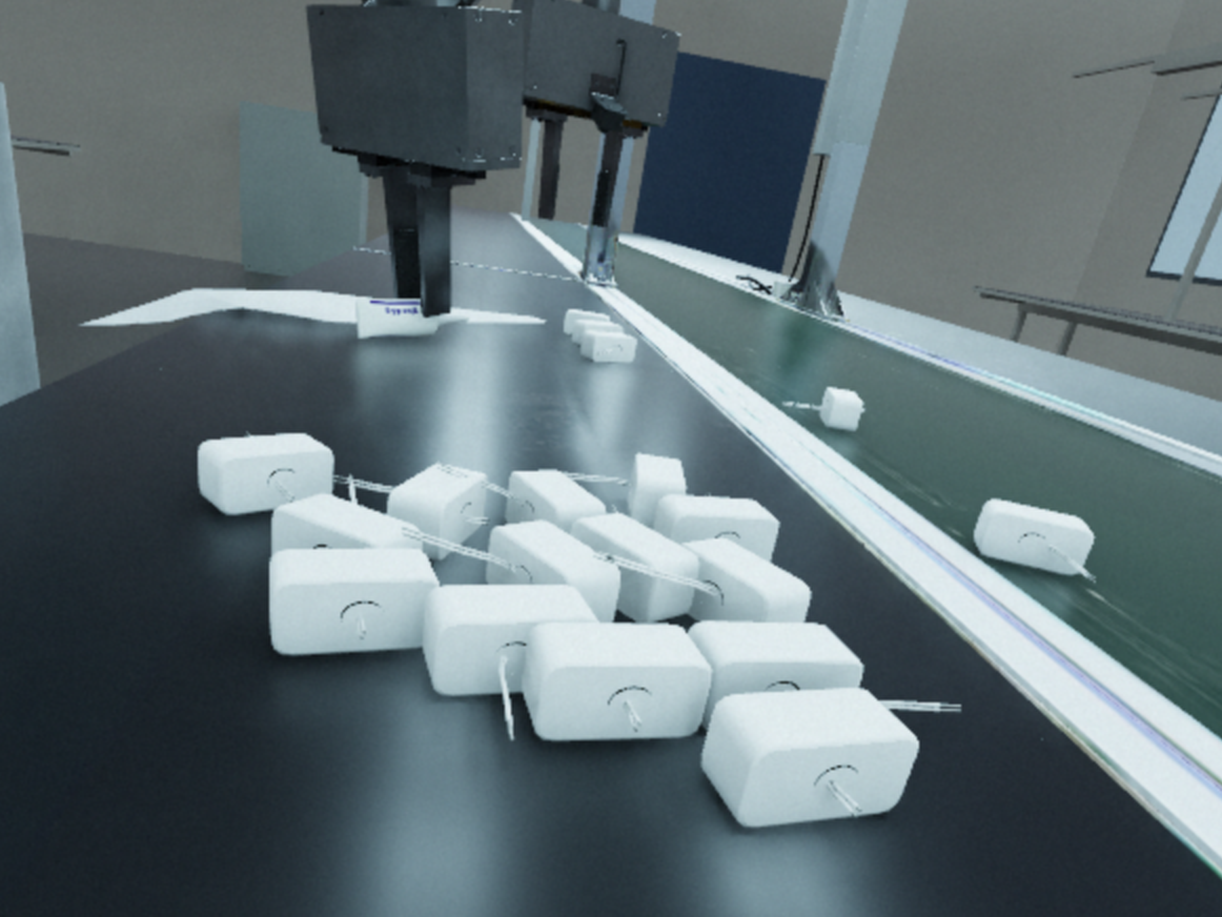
How much length does the white box at 659,667 have, in centimeters? A rough figure will do. Leave out the unit.
4

Is the breadth of the white box at 659,667 smaller than 5 cm? (yes/no)
Yes.

